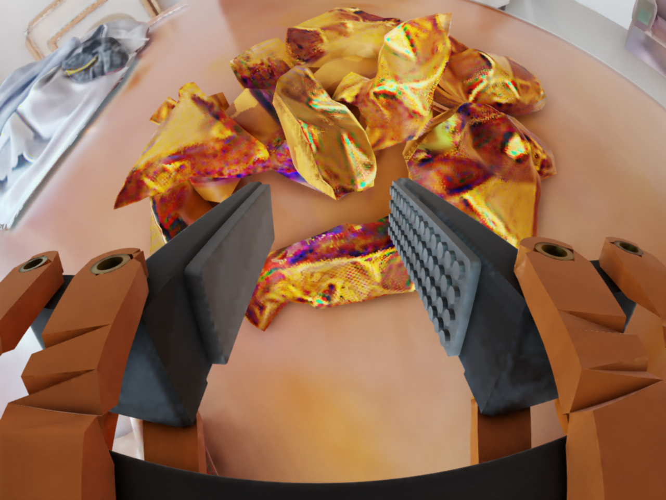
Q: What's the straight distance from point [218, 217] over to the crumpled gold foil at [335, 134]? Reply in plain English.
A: Roughly 8.9cm.
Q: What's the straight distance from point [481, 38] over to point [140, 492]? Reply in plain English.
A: Roughly 36.9cm.
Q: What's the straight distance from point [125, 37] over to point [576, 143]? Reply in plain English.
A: Roughly 70.4cm.
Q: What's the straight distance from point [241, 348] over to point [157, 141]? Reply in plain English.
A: Roughly 11.8cm.
